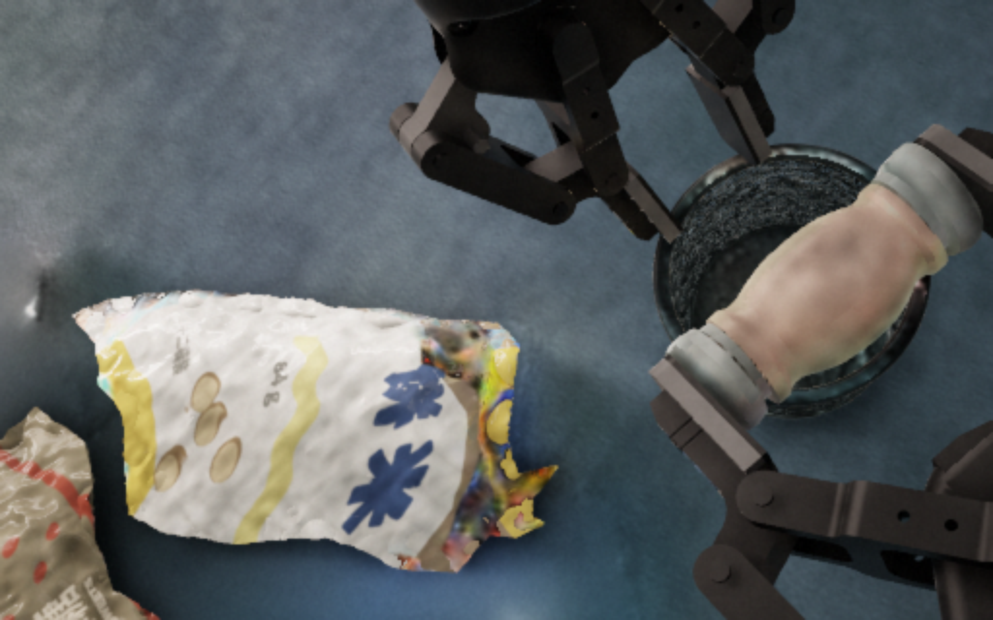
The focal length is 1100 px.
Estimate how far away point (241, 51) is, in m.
0.55
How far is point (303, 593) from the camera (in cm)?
49.1
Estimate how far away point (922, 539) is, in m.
0.22
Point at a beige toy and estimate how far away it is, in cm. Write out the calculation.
Location: (743, 357)
Opposite edges: (787, 239), (877, 338)
Apparent size = √((877 − 787)² + (338 − 239)²) = 134 px
Physical size ≈ 3.3 cm
Distance = focal length × physical size / apparent size = 1100 × 3.3 / 134 = 27.1 cm
